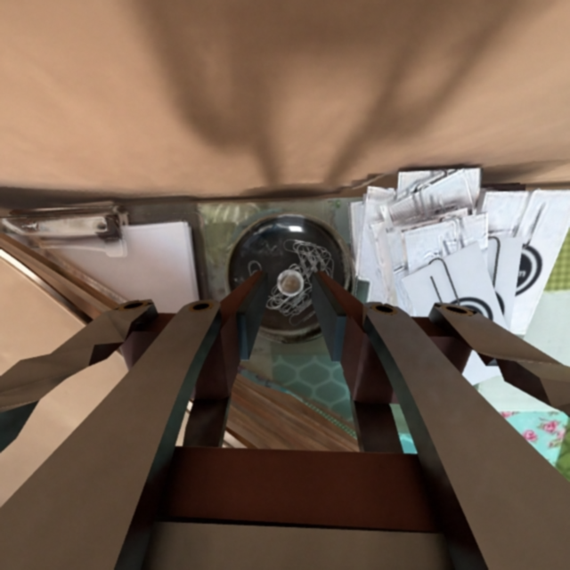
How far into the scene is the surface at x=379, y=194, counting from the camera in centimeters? 10.2
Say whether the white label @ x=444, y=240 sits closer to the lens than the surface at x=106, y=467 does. nope
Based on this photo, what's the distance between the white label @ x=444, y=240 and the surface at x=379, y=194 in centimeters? 4.6
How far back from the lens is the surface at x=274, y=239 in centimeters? 12.2
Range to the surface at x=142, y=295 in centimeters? 13.1
